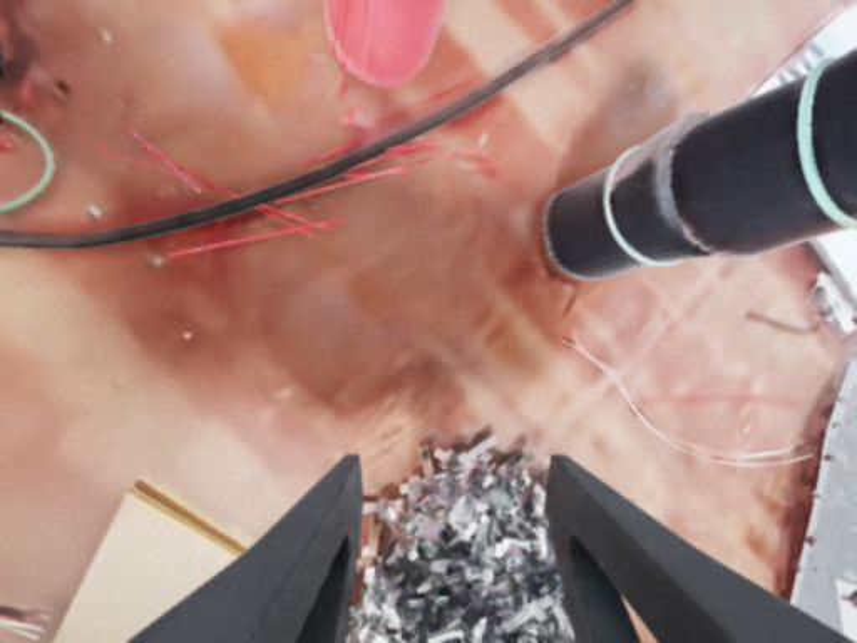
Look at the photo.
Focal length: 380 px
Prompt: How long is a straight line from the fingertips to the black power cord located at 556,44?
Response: The distance from the fingertips to the black power cord is 17.8 centimetres.

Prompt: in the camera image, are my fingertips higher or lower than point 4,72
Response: In the camera image, the fingertips appear lower than point 4,72.

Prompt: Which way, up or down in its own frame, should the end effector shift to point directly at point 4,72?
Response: To aim directly at point 4,72, the end effector must shift, in its own frame, up.

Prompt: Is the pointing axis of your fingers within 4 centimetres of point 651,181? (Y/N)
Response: N.

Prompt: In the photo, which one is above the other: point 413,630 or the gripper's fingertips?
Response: The gripper's fingertips appear above point 413,630 in the photo.

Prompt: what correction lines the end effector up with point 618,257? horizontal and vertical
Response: The sideways and vertical offset from the gripper's axis to point 618,257 is 6.1 centimetres to the right and 3.2 centimetres up.

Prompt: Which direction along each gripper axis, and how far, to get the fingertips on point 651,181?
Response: Using the gripper's own axes, the move from the fingertips to point 651,181 is 5.6 centimetres to the right, 5.8 centimetres up and 4.8 centimetres forward.

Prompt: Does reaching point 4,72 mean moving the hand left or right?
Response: The side of the gripper that point 4,72 is on is the left.

